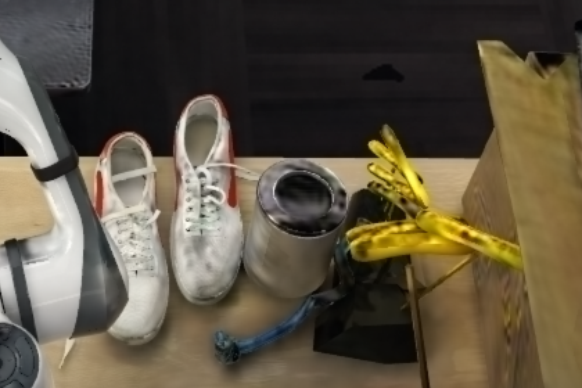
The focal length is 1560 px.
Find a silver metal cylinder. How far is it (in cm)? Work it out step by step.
Location: (309, 216)
Opposite edges: (252, 214), (336, 242)
Size in pixels = √((336 - 252)² + (242 - 214)²) = 89 px
Physical size ≈ 9.5 cm
Distance = focal length · physical size / size in pixels = 1560 · 9.5 / 89 = 166.5 cm
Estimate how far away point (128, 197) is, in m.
1.779
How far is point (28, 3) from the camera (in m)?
1.956
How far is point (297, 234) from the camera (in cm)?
163.2
